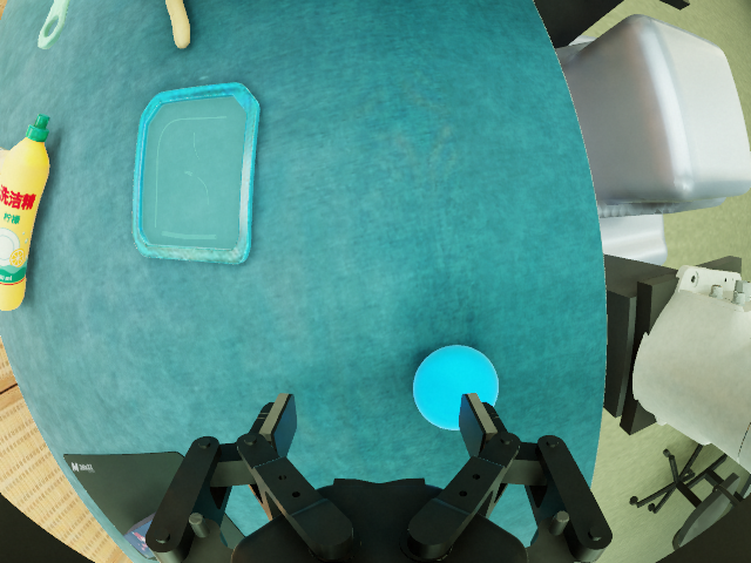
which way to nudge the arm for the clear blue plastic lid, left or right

Left.

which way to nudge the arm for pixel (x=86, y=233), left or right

Left.

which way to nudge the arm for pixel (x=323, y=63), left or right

Left.

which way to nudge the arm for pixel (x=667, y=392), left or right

Right.

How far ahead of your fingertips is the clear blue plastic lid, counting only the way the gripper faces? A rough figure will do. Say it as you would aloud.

Eight centimetres.

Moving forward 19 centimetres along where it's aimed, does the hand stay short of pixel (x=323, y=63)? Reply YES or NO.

NO.

